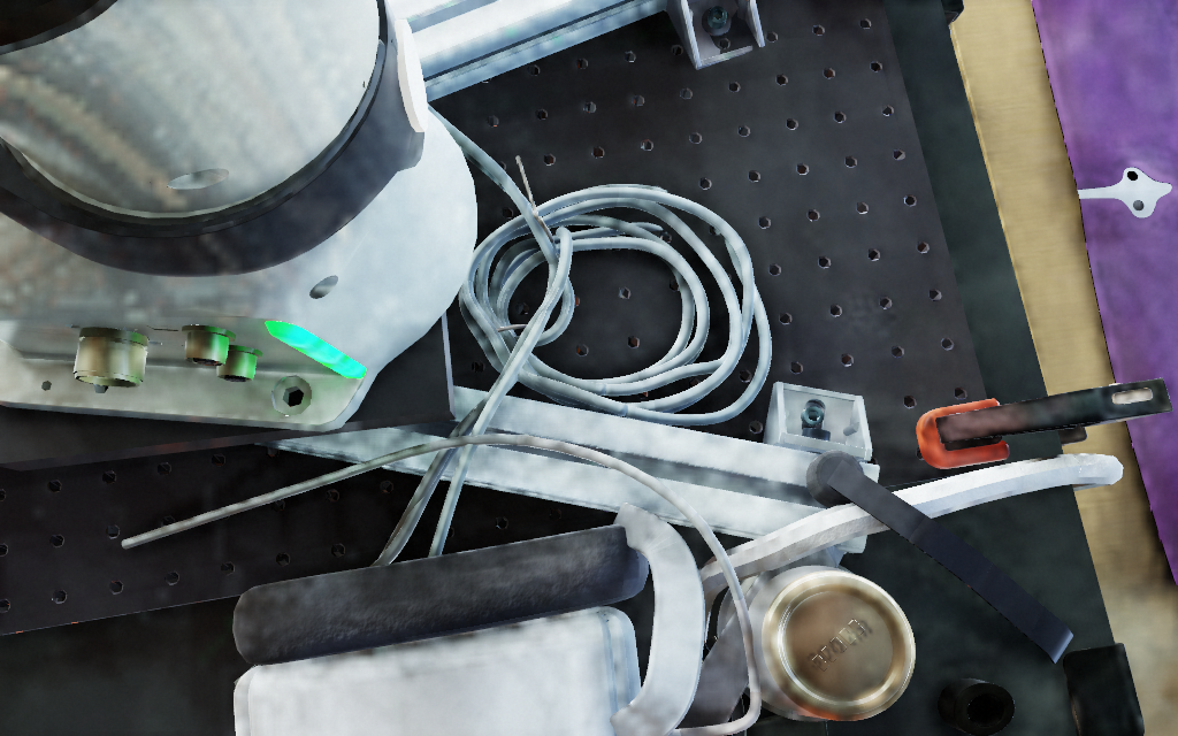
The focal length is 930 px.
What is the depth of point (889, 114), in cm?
48.7
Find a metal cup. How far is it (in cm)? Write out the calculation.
Pixel: (826, 622)
Opposite edges: (753, 653), (912, 632)
Span in the image = √((912 − 753)² + (653 − 632)²) = 160 px
Physical span ≈ 6.2 cm
Distance = focal length × physical span / span in the image = 930 × 6.2 / 160 = 36.0 cm
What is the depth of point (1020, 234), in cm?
57.4
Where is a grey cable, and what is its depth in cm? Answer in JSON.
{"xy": [677, 367], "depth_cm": 43.8}
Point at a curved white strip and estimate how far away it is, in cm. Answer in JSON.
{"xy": [943, 491], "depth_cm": 39.6}
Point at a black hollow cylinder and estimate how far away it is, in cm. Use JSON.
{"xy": [994, 694], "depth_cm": 41.5}
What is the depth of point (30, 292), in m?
0.32
